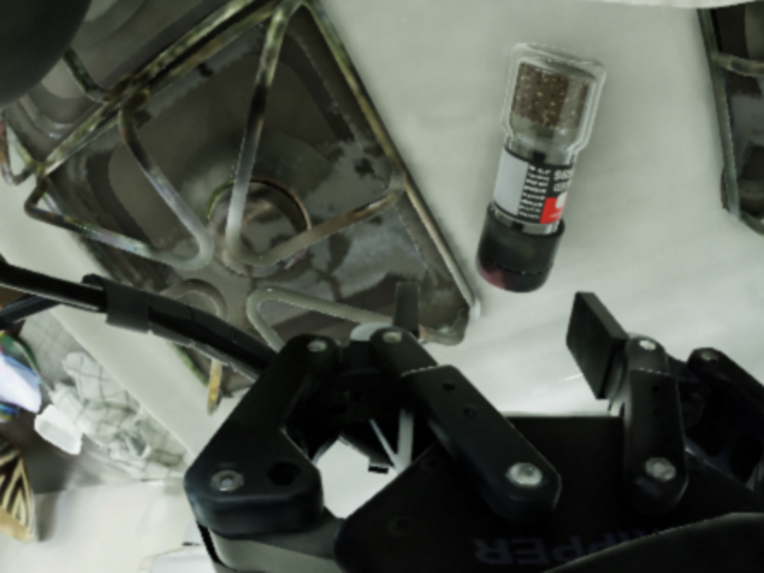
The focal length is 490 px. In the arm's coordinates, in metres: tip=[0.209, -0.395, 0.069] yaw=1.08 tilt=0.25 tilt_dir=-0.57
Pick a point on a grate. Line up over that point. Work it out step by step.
Grate: at (284, 11)
Going straight down, the gripper lands at: (470, 182)
Error right in the image ≈ -0.089 m
Error up in the image ≈ 0.090 m
Image right, in the arm's axes = (cos(yaw), sin(yaw)) = (cos(1.08), sin(1.08)) = (0.471, 0.882)
Image up, in the arm's axes = (-sin(yaw), cos(yaw)) = (-0.882, 0.471)
Move = error right · image right + error up · image up = -0.089 · (0.471, 0.882) + 0.090 · (-0.882, 0.471) = (-0.121, -0.036) m
Target = tip + move = (0.209, -0.395) + (-0.121, -0.036) = (0.088, -0.431) m
Distance to move = √((-0.121)² + (-0.036)²) = 0.126 m
Lined up already (within 0.02 m)? 0.126 ≥ 0.02, so no
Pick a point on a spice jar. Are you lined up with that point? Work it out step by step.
Spice jar: at (510, 243)
Going straight down, the gripper lands at: (470, 182)
Error right in the image ≈ 0.016 m
Error up in the image ≈ -0.012 m
Image right, in the arm's axes = (cos(yaw), sin(yaw)) = (cos(1.08), sin(1.08)) = (0.471, 0.882)
Image up, in the arm's axes = (-sin(yaw), cos(yaw)) = (-0.882, 0.471)
Move = error right · image right + error up · image up = 0.016 · (0.471, 0.882) + (-0.012) · (-0.882, 0.471) = (0.018, 0.008) m
Target = tip + move = (0.209, -0.395) + (0.018, 0.008) = (0.227, -0.387) m
Distance to move = √(0.018² + 0.008²) = 0.01970 m
Lined up (within 0.02 m)? 0.01970 < 0.02, so yes
